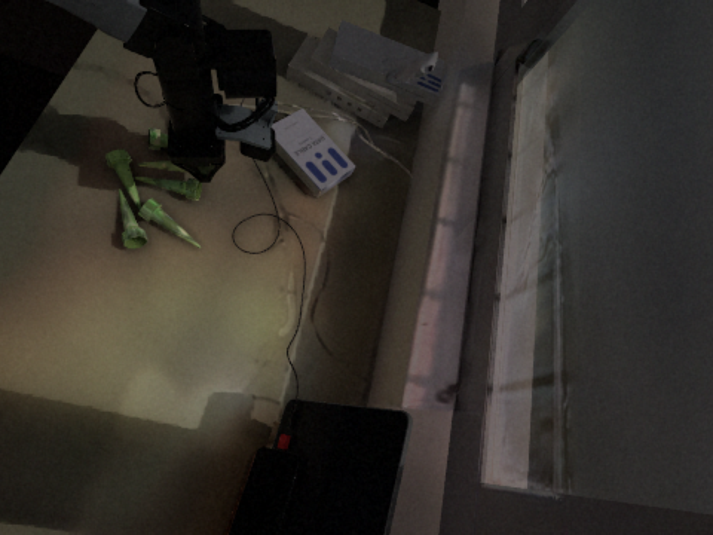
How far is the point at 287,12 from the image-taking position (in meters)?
0.905

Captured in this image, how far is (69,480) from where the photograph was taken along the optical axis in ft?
1.804

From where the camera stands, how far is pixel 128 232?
0.639 meters

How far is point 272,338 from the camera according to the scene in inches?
26.81

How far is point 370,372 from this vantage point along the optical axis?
708 mm

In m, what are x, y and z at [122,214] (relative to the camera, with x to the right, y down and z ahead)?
(-0.337, -0.076, 0.662)

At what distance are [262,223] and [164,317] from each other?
0.205 metres

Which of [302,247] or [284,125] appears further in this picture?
[284,125]

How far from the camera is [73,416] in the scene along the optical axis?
0.573 metres

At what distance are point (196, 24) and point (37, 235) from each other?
398 mm

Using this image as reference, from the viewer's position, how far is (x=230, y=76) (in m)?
0.501

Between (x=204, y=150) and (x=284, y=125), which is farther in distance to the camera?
(x=284, y=125)

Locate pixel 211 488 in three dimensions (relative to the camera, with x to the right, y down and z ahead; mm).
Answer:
(-186, 282, 592)

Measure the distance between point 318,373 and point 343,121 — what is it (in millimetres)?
457

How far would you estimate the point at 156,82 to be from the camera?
767 mm

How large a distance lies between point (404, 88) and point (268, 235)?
36.0cm

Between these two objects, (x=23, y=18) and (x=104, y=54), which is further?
(x=23, y=18)
